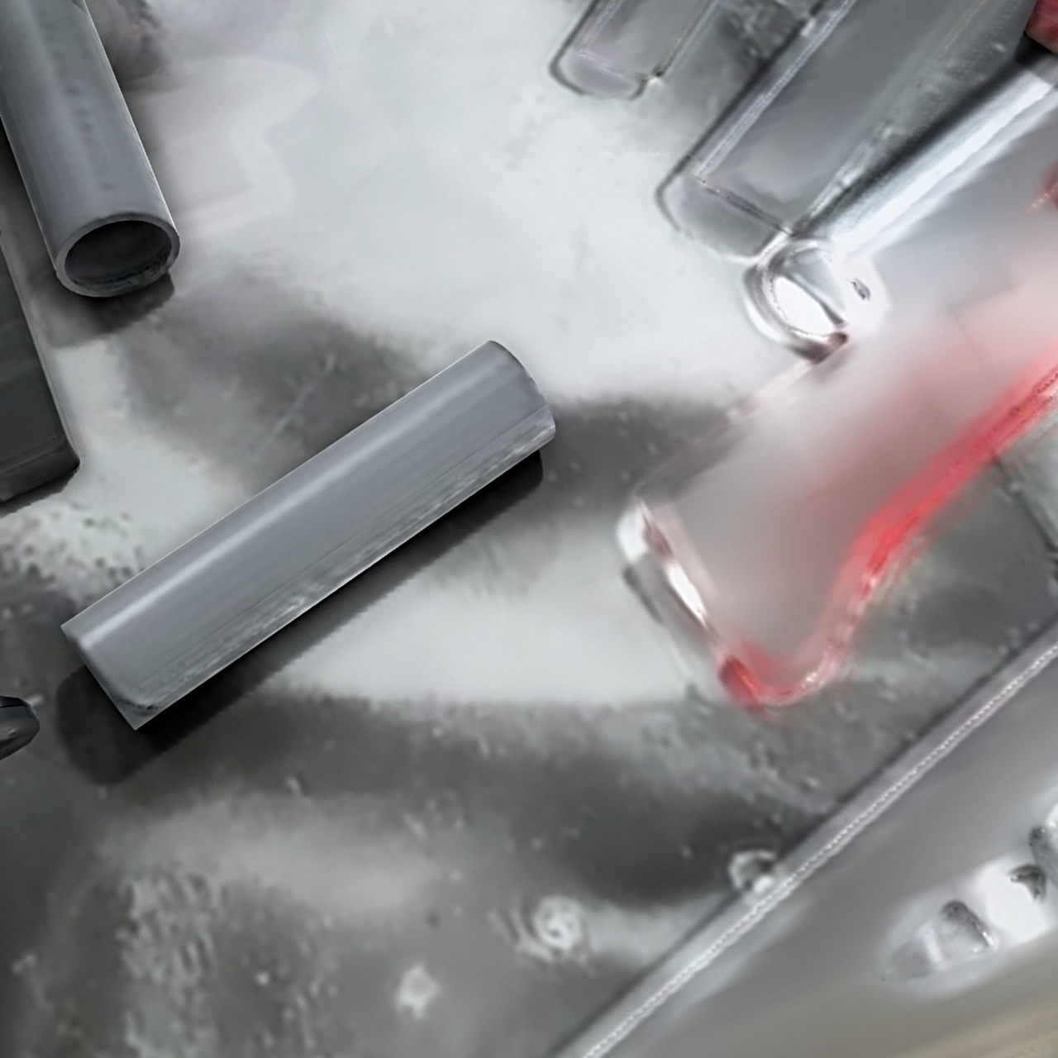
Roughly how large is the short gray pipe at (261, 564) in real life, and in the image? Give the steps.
Physical size ≈ 9.1 cm
Endpoints: (96, 679), (532, 379)
Apparent size = √((532 − 96)² + (679 − 379)²) = 529 px
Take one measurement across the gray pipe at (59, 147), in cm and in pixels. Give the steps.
Physical size ≈ 2.4 cm
Endpoints: (17, 163), (132, 122)
Apparent size = √((132 − 17)² + (163 − 122)²) = 122 px
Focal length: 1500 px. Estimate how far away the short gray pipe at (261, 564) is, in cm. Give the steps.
Distance from the camera = focal length × physical size ÷ apparent size = 1500 × 9.1 ÷ 529 = 25.8 cm
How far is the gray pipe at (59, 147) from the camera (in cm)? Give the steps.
Distance from the camera = focal length × physical size ÷ apparent size = 1500 × 2.4 ÷ 122 = 29.5 cm
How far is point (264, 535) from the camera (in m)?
0.256
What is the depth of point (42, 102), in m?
0.291
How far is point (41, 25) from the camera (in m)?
0.299
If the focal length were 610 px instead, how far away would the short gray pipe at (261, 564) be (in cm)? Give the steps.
Distance from the camera = focal length × physical size ÷ apparent size = 610 × 9.1 ÷ 529 = 10.5 cm
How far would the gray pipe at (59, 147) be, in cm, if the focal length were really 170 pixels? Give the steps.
Distance from the camera = focal length × physical size ÷ apparent size = 170 × 2.4 ÷ 122 = 3.3 cm
